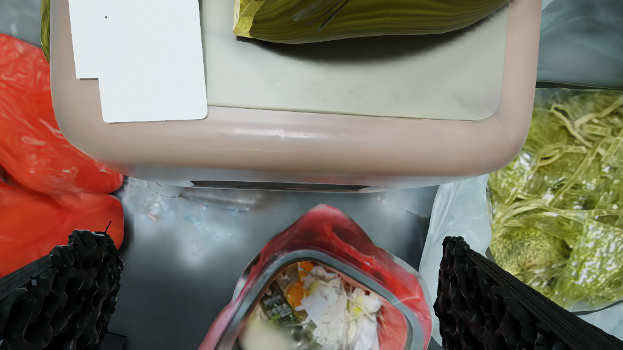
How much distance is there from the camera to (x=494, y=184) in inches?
25.21

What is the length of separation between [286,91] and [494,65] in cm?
11.8

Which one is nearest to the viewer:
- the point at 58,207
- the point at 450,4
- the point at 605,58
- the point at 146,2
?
the point at 450,4

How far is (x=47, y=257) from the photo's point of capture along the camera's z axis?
7.8cm

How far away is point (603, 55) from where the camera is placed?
60.7cm

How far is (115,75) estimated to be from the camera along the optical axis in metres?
0.21

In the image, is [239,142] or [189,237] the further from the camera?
[189,237]

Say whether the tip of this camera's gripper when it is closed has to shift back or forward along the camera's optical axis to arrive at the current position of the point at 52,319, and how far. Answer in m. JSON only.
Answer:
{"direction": "back", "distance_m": 0.024}

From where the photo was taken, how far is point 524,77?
0.24 m

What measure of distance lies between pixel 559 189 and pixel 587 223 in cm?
7.1

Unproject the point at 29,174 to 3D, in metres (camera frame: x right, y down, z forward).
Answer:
(-0.356, 0.000, 0.527)

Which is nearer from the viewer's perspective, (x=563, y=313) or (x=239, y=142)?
(x=563, y=313)

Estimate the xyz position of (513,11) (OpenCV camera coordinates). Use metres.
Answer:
(0.113, -0.092, 0.235)

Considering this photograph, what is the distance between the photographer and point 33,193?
0.55 m

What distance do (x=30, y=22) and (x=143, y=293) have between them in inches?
18.04

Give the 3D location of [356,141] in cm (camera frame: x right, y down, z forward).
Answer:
(2.5, -1.8, 23.0)

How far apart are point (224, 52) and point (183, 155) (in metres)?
0.06

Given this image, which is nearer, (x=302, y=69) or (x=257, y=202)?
(x=302, y=69)

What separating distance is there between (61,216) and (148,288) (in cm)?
19.5

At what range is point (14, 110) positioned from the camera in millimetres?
581

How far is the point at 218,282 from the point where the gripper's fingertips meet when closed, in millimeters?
640

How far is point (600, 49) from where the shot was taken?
0.60m

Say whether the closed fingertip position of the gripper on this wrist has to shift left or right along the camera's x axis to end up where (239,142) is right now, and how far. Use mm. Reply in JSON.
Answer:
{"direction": "left", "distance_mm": 31}

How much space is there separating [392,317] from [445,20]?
41.5 centimetres

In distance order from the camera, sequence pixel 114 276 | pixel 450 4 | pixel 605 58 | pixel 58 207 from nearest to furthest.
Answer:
pixel 114 276, pixel 450 4, pixel 58 207, pixel 605 58

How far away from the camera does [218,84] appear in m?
0.22

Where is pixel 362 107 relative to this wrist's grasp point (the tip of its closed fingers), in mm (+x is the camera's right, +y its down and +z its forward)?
(35, -56, 128)
